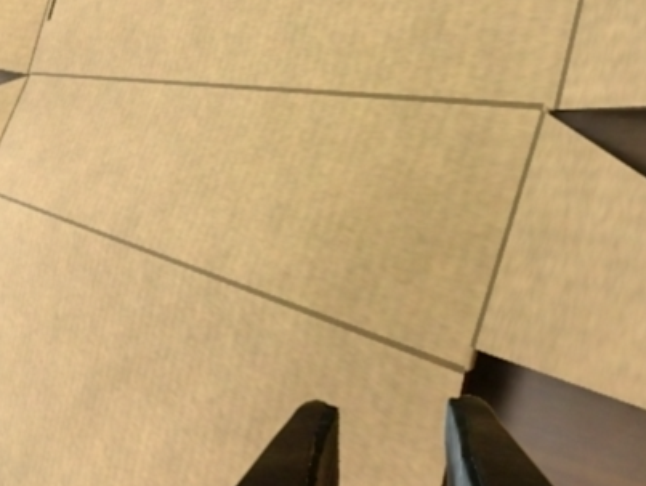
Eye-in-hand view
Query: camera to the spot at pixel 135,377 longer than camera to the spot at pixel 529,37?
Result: Yes
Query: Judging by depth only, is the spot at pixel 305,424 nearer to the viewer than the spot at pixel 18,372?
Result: Yes
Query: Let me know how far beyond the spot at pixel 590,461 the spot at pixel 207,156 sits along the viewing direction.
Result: The spot at pixel 207,156 sits 10.6 cm further back.
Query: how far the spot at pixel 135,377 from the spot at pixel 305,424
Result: Approximately 18.9 cm.
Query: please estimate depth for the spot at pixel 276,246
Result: It's about 21.8 cm away.
